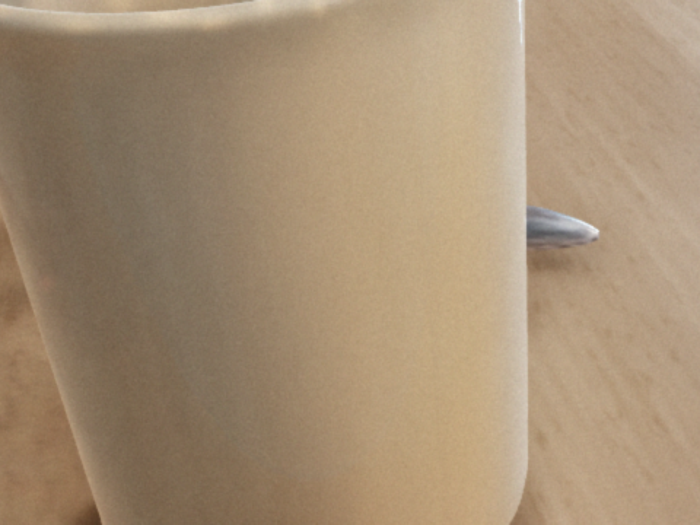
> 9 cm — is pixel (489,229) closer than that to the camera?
no
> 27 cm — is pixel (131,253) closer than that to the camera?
yes
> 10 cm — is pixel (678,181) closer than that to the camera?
no
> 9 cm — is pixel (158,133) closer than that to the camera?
no
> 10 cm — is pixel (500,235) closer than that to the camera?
no
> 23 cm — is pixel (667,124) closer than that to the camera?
no
